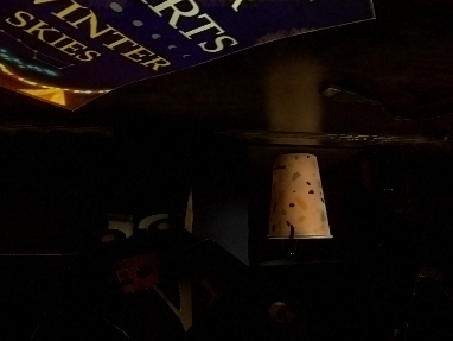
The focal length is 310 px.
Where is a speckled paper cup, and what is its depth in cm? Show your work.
Location: (302, 194)
Edges: (300, 153), (300, 238)
Size in pixels = 238 - 153 = 85 px
Real size ≈ 11.1 cm
Distance from the camera = focal length · real size / size in pixels = 310 · 11.1 / 85 = 40.5 cm
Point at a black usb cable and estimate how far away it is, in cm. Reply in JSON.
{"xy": [327, 89], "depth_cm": 24.0}
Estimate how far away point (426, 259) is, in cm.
12.4
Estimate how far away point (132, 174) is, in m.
0.28
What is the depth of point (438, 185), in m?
0.48
